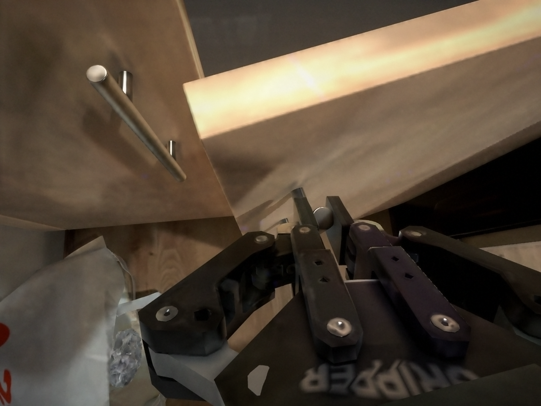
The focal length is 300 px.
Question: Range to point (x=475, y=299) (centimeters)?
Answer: approximately 11.1 cm

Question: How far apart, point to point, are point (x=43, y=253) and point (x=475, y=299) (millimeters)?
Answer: approximately 848 mm

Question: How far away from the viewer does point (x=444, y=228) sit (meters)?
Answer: approximately 0.597 m

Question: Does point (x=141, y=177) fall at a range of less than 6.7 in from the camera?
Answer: no

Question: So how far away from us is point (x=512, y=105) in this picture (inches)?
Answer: approximately 6.9 in

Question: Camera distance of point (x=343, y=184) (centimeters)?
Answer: approximately 23.0 cm

